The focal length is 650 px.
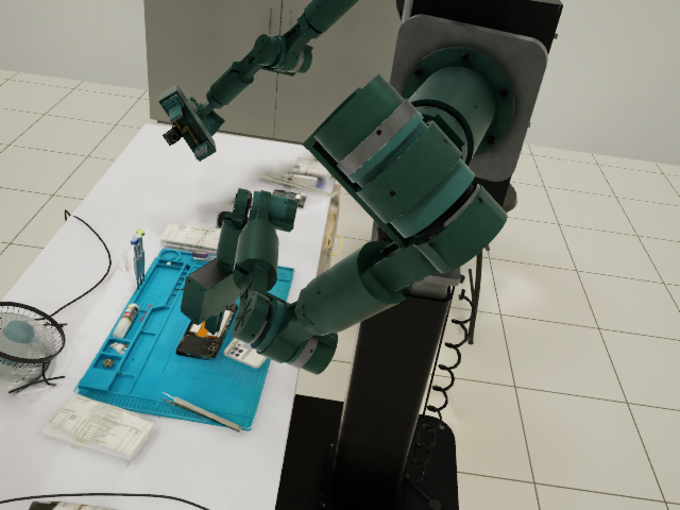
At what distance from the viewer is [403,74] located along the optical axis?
0.69 metres

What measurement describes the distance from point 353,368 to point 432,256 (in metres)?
0.68

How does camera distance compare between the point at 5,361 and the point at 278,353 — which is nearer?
the point at 278,353

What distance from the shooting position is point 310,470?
147.1 centimetres

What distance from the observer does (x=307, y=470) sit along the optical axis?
1.47m

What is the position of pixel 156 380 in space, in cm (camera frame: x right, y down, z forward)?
(-32.3, 22.2, 114.2)

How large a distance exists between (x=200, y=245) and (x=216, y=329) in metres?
0.31

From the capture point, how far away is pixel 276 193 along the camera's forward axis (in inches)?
67.71

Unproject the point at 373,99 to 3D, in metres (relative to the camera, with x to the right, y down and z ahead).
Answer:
(0.026, -0.119, 0.494)

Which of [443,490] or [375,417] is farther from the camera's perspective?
[443,490]

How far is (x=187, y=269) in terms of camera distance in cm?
141.1

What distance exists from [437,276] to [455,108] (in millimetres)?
490

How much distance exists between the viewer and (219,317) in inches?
46.94

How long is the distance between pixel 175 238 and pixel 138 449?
570mm

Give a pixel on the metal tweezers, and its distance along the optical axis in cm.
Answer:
(189, 408), 109.4 cm

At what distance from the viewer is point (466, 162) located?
0.59 metres

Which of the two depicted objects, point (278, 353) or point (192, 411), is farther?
point (192, 411)

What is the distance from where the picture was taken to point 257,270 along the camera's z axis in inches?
33.61

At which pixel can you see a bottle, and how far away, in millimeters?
(131,313), 1245 millimeters

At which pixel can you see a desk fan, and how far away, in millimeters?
(27, 344), 1101 millimeters

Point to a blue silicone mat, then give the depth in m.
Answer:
(148, 338), 1.225 m
